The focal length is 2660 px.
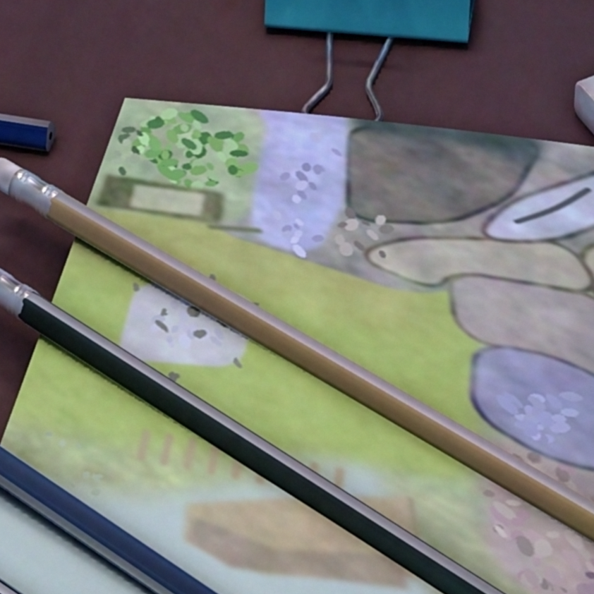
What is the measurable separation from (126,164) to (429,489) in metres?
0.116

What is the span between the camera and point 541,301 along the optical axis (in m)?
0.561

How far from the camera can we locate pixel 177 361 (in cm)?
55.4

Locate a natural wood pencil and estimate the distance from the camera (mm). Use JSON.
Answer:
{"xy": [359, 389], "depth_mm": 542}

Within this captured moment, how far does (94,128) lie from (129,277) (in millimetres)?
66

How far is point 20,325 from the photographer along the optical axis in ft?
1.915

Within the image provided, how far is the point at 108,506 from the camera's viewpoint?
0.528 m

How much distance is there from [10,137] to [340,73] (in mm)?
81

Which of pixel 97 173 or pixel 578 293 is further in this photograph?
pixel 97 173

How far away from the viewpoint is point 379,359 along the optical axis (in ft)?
1.808

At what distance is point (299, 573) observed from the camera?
1.685 ft

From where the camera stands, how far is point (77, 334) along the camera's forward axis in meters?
0.553

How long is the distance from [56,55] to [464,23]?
0.325 feet

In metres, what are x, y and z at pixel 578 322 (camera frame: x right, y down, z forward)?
(0.059, 0.005, 0.557)

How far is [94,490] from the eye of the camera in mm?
531

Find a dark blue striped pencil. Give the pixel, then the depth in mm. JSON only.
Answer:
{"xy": [126, 553], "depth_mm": 512}

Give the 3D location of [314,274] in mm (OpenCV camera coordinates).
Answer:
(4, -5, 569)

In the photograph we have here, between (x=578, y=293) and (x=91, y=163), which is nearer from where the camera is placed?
(x=578, y=293)

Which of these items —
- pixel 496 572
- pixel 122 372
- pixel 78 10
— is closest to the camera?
pixel 496 572
